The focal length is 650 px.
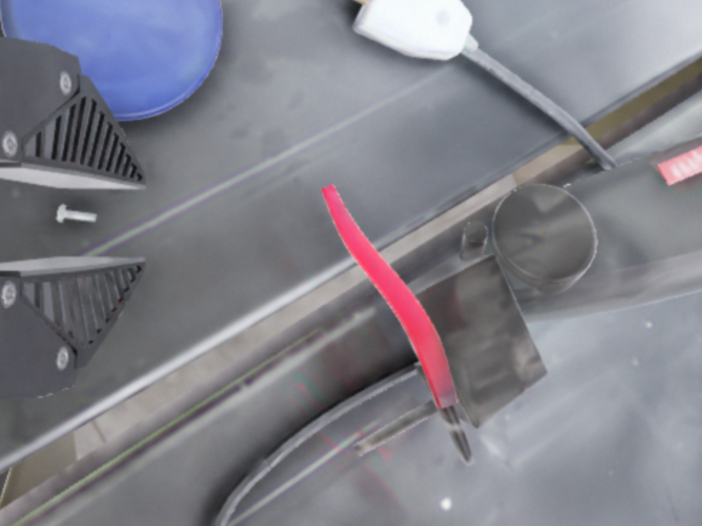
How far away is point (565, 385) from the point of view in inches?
11.37

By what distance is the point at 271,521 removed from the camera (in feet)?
0.831

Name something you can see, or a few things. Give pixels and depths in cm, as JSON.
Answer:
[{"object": "white power plug", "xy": [397, 0], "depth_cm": 23.9}]

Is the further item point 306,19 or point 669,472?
point 669,472

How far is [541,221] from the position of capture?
0.219m

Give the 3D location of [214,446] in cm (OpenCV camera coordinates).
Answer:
(-5.0, 6.8, 24.6)

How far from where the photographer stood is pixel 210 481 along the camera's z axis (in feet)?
0.807

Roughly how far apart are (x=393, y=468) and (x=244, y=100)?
0.156m

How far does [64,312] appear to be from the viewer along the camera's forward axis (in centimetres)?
15.9

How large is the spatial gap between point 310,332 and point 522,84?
0.439ft

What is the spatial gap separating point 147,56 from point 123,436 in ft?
0.480

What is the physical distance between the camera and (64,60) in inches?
6.02

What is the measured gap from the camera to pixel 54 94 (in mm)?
149

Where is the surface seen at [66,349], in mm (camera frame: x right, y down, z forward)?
(-68, 21, 158)

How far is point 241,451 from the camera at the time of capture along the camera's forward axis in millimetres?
249

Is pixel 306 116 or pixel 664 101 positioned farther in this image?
pixel 664 101

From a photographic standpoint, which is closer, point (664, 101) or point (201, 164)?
point (201, 164)

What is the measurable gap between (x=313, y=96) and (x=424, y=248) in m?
0.087
